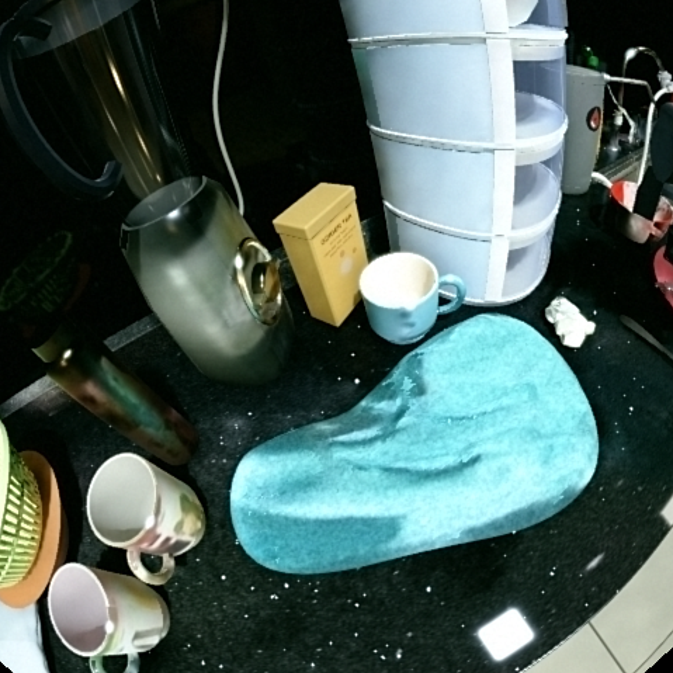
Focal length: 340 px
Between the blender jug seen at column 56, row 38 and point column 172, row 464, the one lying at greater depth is point column 172, row 464.
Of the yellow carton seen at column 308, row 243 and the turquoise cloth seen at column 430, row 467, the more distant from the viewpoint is the yellow carton.
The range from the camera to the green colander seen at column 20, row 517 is 0.216 meters.
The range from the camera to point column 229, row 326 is 0.324 meters.
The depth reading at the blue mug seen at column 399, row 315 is 0.344 meters.
